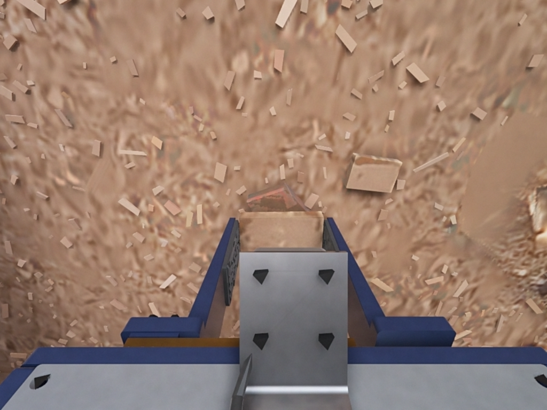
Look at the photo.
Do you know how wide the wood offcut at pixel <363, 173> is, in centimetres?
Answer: 3.4 cm wide.
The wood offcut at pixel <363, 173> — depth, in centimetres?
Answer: That's 18.9 cm.
